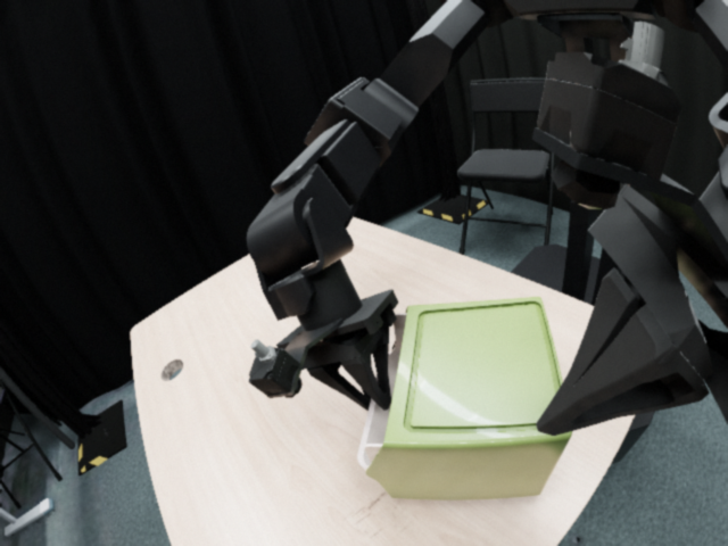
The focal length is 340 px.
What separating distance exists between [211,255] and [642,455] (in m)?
1.865

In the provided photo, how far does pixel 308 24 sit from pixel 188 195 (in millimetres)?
1079

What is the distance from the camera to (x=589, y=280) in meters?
0.916

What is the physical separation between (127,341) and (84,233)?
0.576 metres

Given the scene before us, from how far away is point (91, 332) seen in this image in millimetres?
1261

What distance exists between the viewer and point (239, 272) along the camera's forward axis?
0.724m

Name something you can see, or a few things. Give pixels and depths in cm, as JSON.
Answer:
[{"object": "green box", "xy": [453, 414], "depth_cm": 20.3}]

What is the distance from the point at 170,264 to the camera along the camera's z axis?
4.638 feet

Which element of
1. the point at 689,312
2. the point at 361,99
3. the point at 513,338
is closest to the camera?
the point at 689,312

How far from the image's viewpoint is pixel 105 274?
126.1 cm

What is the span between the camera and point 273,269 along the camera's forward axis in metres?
0.275

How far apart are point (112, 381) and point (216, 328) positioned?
140.2 cm

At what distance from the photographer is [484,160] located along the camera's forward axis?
143.5cm

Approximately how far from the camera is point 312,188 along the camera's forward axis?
281 mm

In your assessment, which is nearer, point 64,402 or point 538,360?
point 538,360

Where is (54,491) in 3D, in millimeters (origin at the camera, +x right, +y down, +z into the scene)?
(-1462, 1033, 843)

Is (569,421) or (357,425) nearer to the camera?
(569,421)

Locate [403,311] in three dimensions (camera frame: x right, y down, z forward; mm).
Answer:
(58, 56, 491)
